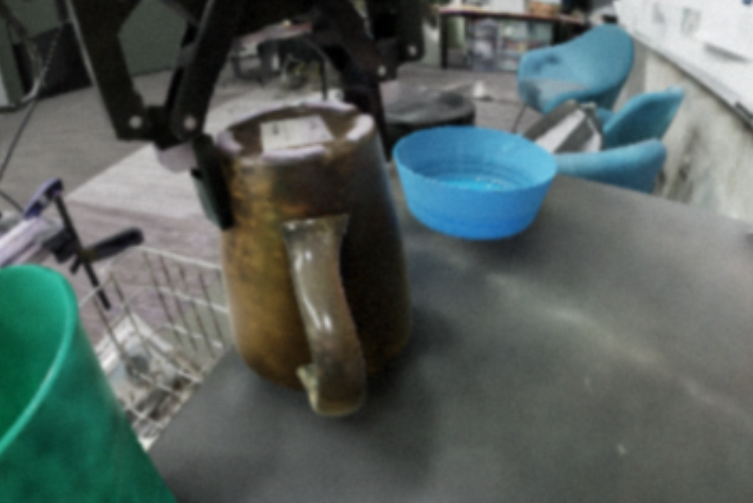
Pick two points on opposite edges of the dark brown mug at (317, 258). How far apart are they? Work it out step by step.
Real size ≈ 7.9 cm
Opposite edges: (220, 271), (402, 248)
Size in the image = √((402 - 220)² + (271 - 248)²) = 183 px
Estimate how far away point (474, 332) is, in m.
0.23
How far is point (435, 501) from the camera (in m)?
0.16
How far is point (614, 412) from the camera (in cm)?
18.4
